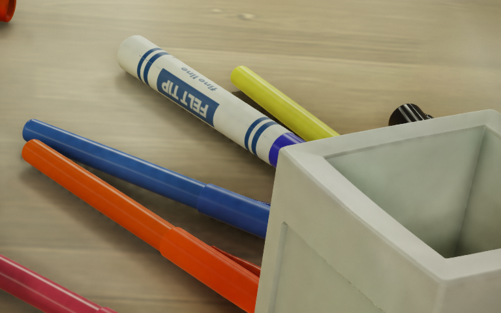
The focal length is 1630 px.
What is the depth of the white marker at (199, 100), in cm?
60.1
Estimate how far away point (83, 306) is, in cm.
47.5
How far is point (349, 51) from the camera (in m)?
0.689
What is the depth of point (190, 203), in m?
0.548
